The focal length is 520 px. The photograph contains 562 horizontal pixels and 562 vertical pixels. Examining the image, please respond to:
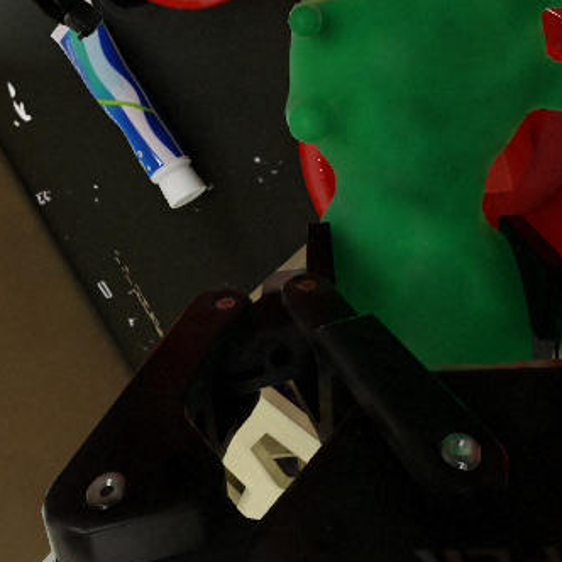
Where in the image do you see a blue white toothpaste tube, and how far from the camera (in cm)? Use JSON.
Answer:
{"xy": [153, 141], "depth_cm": 37.8}

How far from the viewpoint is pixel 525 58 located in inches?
3.80

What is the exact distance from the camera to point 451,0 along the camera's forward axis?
0.297 feet

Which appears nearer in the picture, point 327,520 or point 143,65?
point 327,520

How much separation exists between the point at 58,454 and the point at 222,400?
563 mm

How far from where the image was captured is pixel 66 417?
629 mm

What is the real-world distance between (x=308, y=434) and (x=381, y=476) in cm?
18.4

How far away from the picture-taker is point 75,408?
0.637 metres

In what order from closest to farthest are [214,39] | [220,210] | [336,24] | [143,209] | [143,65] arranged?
[336,24]
[214,39]
[143,65]
[220,210]
[143,209]

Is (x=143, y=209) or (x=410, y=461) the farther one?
(x=143, y=209)

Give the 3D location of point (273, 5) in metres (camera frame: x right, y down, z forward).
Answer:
(-0.005, -0.169, 0.295)

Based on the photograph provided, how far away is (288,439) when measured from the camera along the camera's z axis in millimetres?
273

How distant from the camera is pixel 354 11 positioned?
96mm

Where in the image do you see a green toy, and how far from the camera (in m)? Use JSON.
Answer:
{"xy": [396, 66], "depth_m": 0.094}

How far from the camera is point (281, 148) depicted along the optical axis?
35.4 centimetres

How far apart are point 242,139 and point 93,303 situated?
365mm

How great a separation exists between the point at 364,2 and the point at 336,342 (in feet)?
0.218

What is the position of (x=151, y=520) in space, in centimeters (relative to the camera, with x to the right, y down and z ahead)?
(-1.6, 3.0, 7.6)

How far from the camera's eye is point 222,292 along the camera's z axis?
0.405ft
